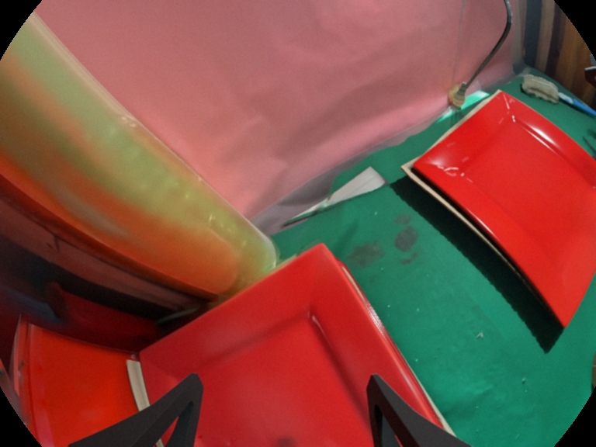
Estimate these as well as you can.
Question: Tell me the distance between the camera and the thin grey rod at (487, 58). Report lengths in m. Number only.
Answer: 0.166

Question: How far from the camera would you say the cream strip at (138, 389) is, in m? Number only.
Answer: 0.178

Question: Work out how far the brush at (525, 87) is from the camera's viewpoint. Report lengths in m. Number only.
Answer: 0.232

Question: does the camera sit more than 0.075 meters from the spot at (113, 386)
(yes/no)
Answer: yes

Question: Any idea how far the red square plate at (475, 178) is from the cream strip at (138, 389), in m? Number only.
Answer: 0.470

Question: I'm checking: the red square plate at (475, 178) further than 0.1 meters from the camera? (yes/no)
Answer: yes

